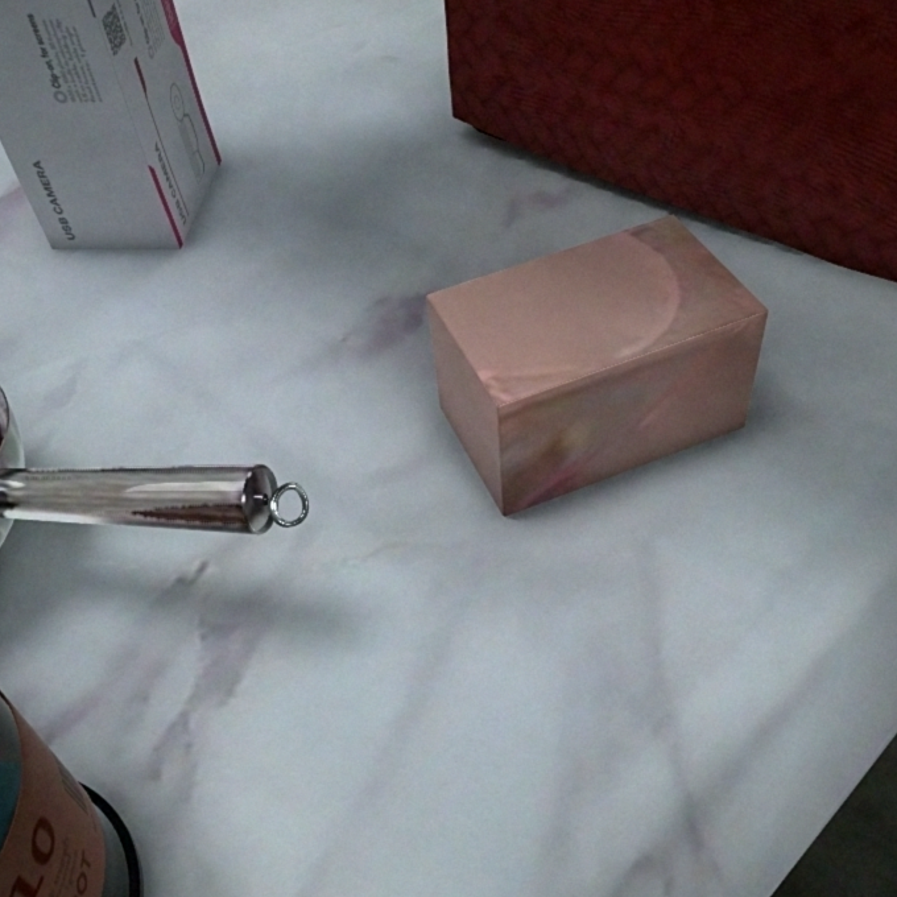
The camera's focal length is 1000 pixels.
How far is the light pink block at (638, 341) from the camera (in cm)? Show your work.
Real span: about 11.5 cm
Edges: (443, 414), (756, 298)
Span in pixels = sqrt((756 - 443)^2 + (414 - 298)^2) = 334 px
Depth = focal length * real span / span in pixels = 1000 * 11.5 / 334 = 34.4 cm
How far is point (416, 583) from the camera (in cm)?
33.6
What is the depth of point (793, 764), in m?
0.298
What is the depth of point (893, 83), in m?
0.358
